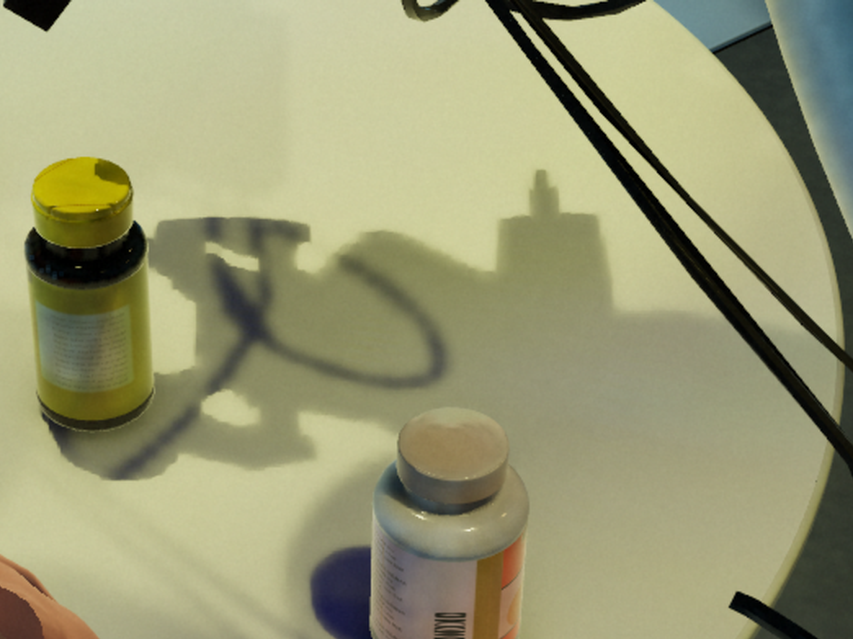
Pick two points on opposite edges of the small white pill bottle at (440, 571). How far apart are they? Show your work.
Physical size: about 5.6 cm
Endpoints: (371, 568), (524, 575)
Size in pixels = sqrt((524 - 371)^2 + (575 - 568)^2) = 153 px
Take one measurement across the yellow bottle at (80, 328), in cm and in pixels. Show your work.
Physical size: about 4.8 cm
Endpoints: (31, 331), (149, 324)
Size in pixels = sqrt((149 - 31)^2 + (331 - 324)^2) = 118 px
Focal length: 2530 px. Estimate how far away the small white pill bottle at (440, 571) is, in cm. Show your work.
Distance from the camera = focal length * physical size / size in pixels = 2530 * 5.6 / 153 = 92.6 cm
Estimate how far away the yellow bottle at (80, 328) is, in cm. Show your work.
Distance from the camera = focal length * physical size / size in pixels = 2530 * 4.8 / 118 = 102.9 cm
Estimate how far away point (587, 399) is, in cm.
106.4
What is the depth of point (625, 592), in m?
0.974
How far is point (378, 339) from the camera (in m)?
1.097
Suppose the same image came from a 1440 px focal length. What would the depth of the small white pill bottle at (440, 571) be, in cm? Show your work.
Distance from the camera = focal length * physical size / size in pixels = 1440 * 5.6 / 153 = 52.7 cm
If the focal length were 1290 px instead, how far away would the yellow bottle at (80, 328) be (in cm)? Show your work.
Distance from the camera = focal length * physical size / size in pixels = 1290 * 4.8 / 118 = 52.5 cm
